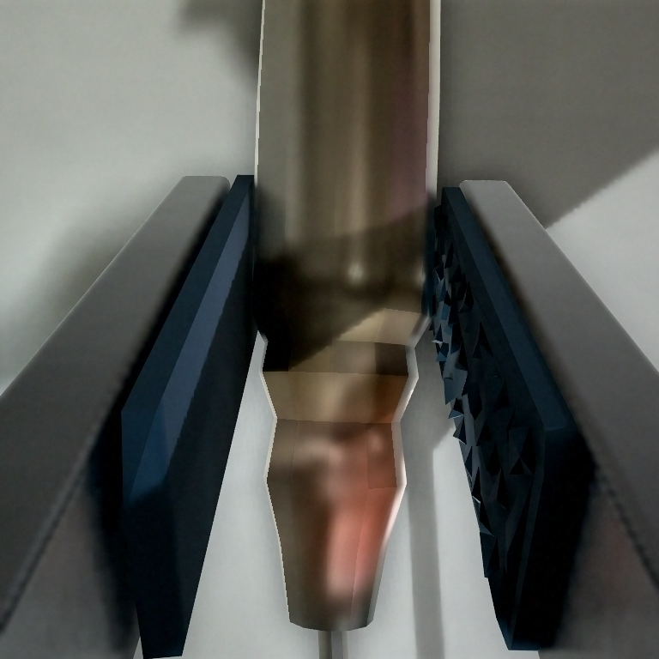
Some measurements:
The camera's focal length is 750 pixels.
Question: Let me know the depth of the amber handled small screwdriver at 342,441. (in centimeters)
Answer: 8.2 centimetres

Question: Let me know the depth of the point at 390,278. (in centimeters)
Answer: 8.1 centimetres

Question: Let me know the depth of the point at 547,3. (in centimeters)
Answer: 11.7 centimetres

